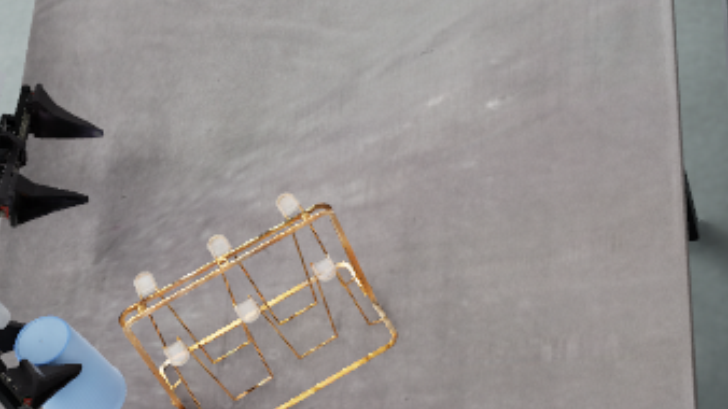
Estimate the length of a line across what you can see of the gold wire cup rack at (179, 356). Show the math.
Real size ≈ 18.9 cm
Edges: (209, 239), (303, 399)
Apparent size = sqrt((303 - 209)^2 + (399 - 239)^2) = 186 px
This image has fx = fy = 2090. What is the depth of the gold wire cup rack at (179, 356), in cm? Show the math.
Distance = focal length * real size / apparent size = 2090 * 18.9 / 186 = 212.4 cm
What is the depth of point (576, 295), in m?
2.10
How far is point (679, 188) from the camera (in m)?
2.14
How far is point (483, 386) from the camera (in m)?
2.07
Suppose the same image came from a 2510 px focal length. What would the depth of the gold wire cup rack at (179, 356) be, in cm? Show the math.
Distance = focal length * real size / apparent size = 2510 * 18.9 / 186 = 255.0 cm
